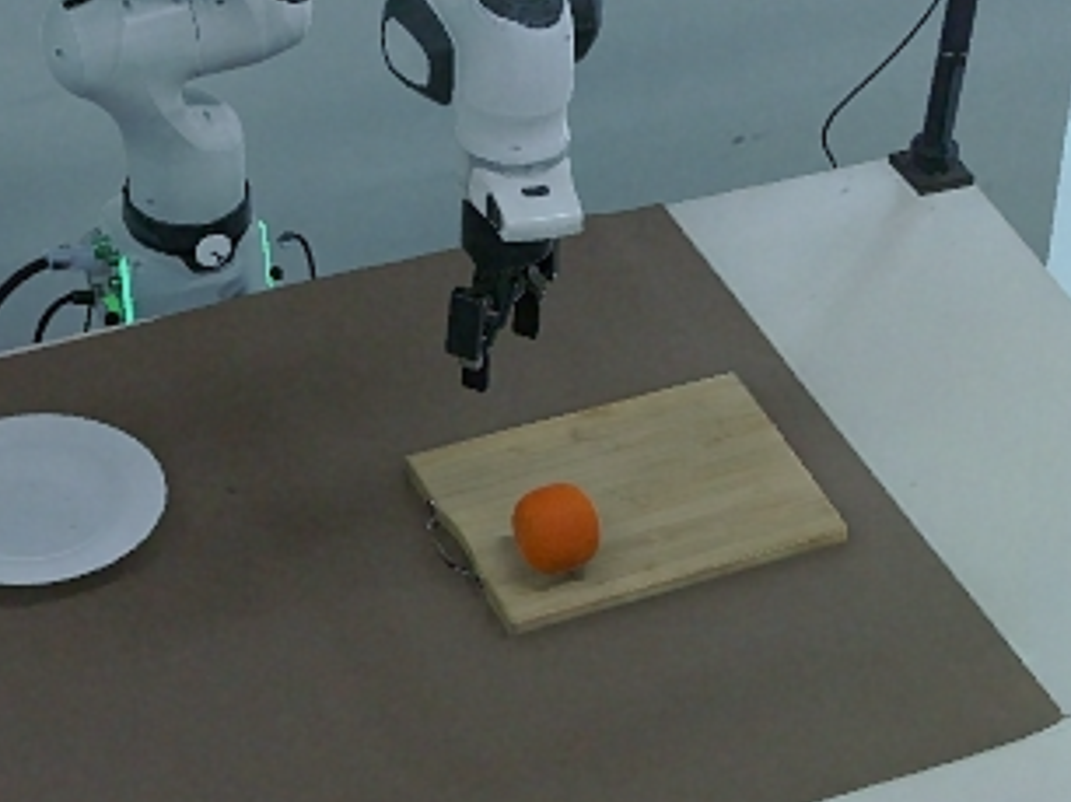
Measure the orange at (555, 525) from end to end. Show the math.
Real size ≈ 7.5 cm
Endpoints: (536, 486), (576, 566)
Size in pixels = √((576 − 536)² + (566 − 486)²) = 89 px
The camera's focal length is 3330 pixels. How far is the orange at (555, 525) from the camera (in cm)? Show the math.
Distance from the camera = focal length × real size ÷ size in pixels = 3330 × 7.5 ÷ 89 = 280.6 cm
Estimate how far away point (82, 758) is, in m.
2.653
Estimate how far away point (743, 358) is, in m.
3.131
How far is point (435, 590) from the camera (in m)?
2.843
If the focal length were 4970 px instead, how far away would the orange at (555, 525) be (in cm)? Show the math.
Distance from the camera = focal length × real size ÷ size in pixels = 4970 × 7.5 ÷ 89 = 418.8 cm
